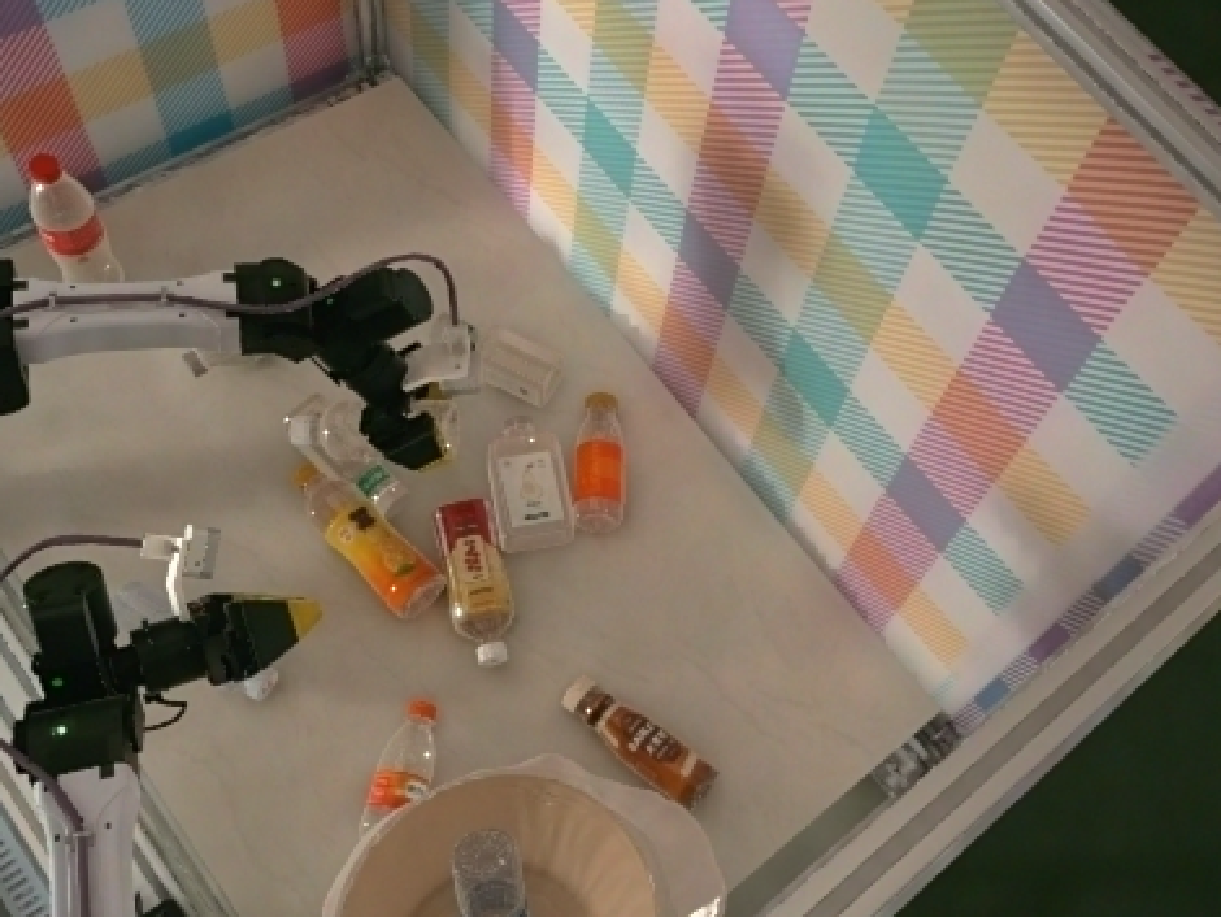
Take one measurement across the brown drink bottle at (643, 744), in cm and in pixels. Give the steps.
Actual size ≈ 17.3 cm
Edge pixels: (579, 695), (706, 793)
Size in pixels = sqrt((706 - 579)^2 + (793 - 695)^2) = 160 px
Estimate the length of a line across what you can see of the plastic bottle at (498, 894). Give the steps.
Actual size ≈ 6.1 cm
Edge pixels: (457, 901), (524, 891)
Size in pixels = sqrt((524 - 457)^2 + (901 - 891)^2) = 68 px
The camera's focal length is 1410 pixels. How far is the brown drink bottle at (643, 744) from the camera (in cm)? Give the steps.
Distance = focal length * actual size / size in pixels = 1410 * 17.3 / 160 = 152.5 cm
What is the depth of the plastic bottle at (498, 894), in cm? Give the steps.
Distance = focal length * actual size / size in pixels = 1410 * 6.1 / 68 = 126.5 cm
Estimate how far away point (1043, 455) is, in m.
1.21
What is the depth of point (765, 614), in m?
1.64
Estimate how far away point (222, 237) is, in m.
1.73
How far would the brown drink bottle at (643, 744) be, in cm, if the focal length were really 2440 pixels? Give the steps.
Distance = focal length * actual size / size in pixels = 2440 * 17.3 / 160 = 263.8 cm
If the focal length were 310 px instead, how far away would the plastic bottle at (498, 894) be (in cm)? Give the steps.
Distance = focal length * actual size / size in pixels = 310 * 6.1 / 68 = 27.8 cm
